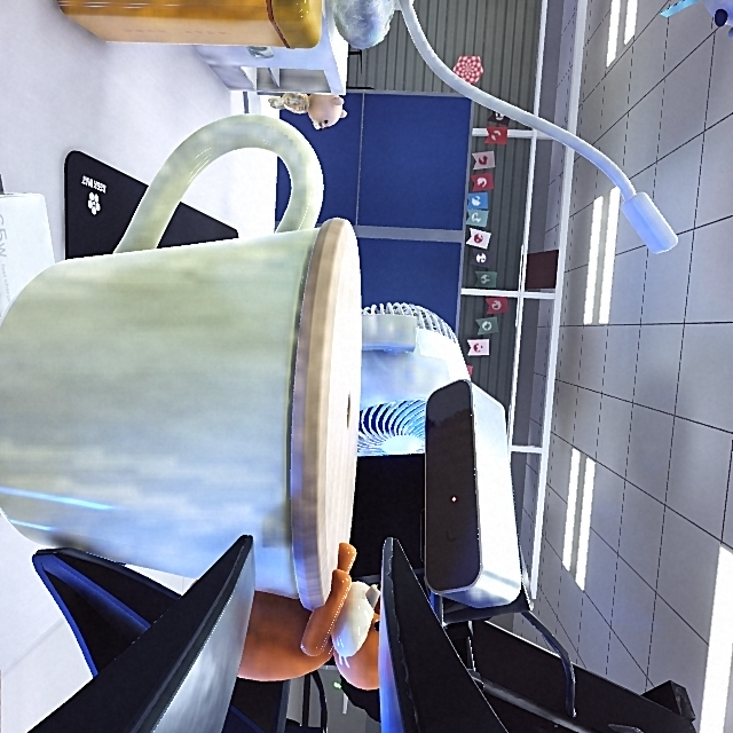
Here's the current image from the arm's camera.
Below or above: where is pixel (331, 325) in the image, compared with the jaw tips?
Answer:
above
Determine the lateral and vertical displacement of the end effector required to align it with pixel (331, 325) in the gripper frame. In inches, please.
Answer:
0.1 in to the right; 1.7 in up
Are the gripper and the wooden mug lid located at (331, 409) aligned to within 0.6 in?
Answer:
nope
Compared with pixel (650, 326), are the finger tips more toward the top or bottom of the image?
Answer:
bottom
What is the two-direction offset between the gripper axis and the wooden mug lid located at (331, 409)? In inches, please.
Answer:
0.1 in to the right; 1.1 in up
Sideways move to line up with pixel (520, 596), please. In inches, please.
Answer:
2.9 in to the right
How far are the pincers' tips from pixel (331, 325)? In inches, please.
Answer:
approximately 1.8 in
